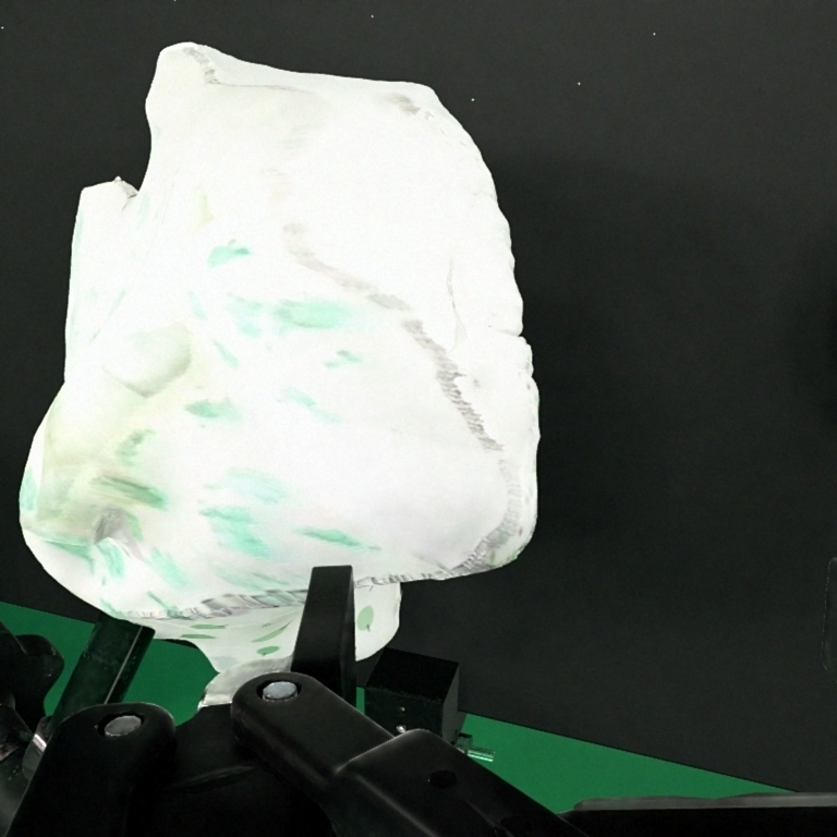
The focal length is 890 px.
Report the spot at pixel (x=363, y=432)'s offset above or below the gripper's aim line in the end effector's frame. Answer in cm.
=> 1.0 cm up
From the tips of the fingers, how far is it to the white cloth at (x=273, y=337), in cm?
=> 9.9 cm
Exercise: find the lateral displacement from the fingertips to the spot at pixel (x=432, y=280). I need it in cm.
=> 2.5 cm to the left
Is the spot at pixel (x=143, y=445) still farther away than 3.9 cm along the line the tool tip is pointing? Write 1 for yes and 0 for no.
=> 1
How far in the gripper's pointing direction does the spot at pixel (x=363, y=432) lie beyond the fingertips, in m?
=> 0.069 m
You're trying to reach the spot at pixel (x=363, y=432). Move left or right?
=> left
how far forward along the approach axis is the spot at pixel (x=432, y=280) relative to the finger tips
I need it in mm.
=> 83 mm
